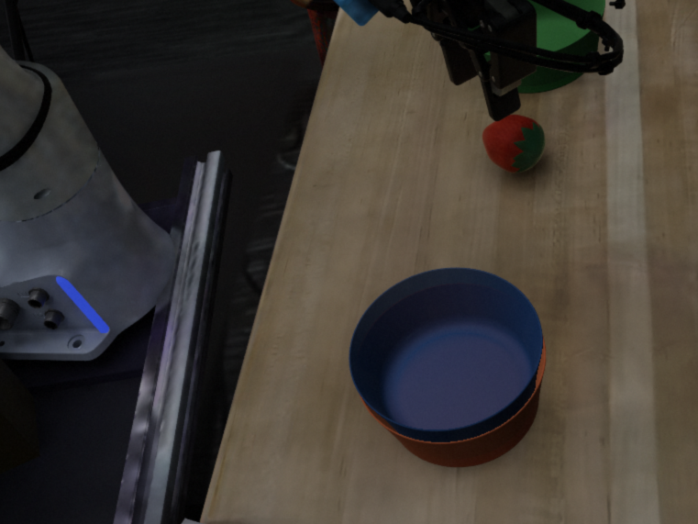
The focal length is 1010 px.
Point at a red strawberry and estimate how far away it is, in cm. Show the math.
Location: (515, 148)
Endpoints: (488, 155), (543, 131)
Apparent size = √((543 - 488)² + (155 - 131)²) = 60 px
Actual size ≈ 4.5 cm
Depth = focal length × actual size / apparent size = 1010 × 4.5 / 60 = 75.8 cm
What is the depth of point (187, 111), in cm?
265.5
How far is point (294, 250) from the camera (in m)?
0.805
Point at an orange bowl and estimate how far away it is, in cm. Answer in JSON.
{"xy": [512, 434], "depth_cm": 60.9}
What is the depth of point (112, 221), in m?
0.862
